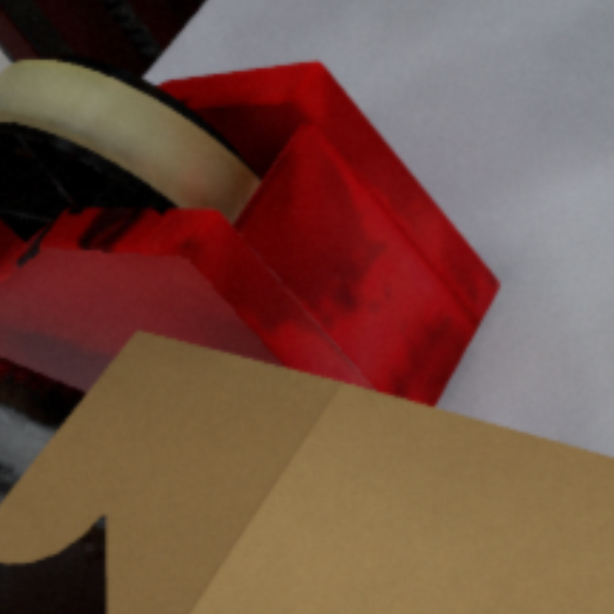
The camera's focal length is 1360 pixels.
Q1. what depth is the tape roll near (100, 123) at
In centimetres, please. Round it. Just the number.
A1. 29

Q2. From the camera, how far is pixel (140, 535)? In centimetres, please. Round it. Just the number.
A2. 26

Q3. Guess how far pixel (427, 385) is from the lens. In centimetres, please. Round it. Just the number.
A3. 34

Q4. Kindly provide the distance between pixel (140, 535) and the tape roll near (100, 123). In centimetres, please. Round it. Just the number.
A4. 9

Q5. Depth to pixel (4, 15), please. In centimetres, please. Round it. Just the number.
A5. 87

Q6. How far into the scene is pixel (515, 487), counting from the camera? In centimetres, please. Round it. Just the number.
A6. 24

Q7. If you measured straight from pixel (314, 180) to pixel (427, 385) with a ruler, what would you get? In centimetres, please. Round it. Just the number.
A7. 7

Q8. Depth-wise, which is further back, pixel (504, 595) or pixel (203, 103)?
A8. pixel (203, 103)

